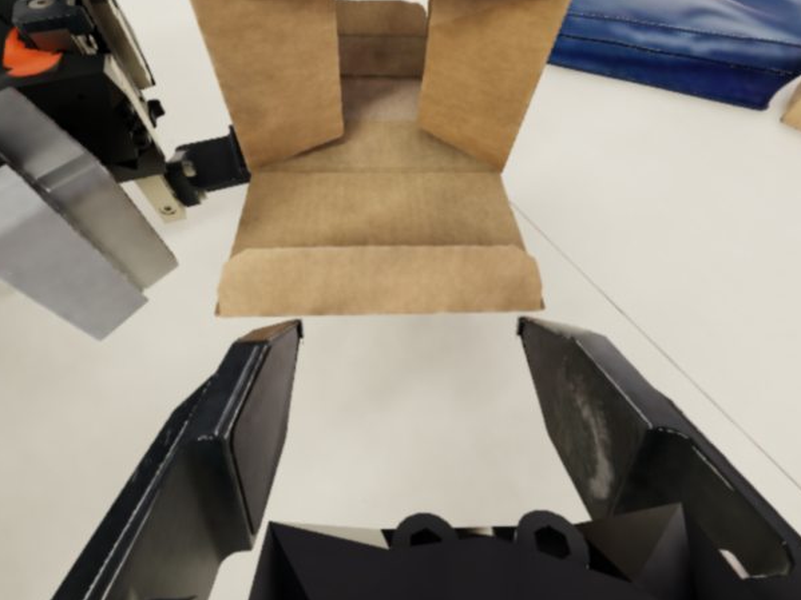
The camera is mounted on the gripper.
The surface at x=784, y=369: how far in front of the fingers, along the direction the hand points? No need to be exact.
Approx. 7 centimetres.
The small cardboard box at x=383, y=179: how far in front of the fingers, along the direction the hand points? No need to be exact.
Approx. 6 centimetres.
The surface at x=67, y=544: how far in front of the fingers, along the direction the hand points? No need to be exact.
Approx. 1 centimetre.
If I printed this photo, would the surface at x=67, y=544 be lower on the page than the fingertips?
Yes.
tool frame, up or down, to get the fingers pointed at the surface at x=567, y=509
Move down.
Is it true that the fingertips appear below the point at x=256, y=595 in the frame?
No.
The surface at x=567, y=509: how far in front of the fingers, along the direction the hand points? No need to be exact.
Approx. 2 centimetres.
